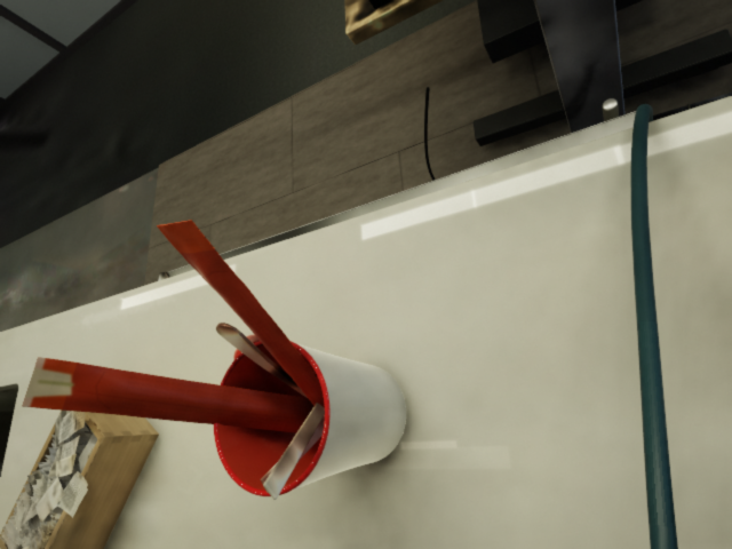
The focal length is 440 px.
Distance of the dark blue power cord at 666,517 from the lens in inches? Answer in a sentence.
The dark blue power cord at 666,517 sits 6.3 inches from the camera.
For point 456,323 and point 574,384, how much farther from the camera is the first in inches? Answer in a sentence.
Relative to the camera, point 456,323 is deeper than point 574,384 by 2.0 inches.
I'd like to know the distance between the wrapped stirrer at 286,460 and the dark blue power cord at 666,517. Report lengths in inches. Answer in a sentence.
A straight line from the wrapped stirrer at 286,460 to the dark blue power cord at 666,517 would be 6.4 inches long.
Give me the range from the camera to point 198,336. Report lengths in inches. Answer in a sentence.
Point 198,336 has a depth from the camera of 18.9 inches.
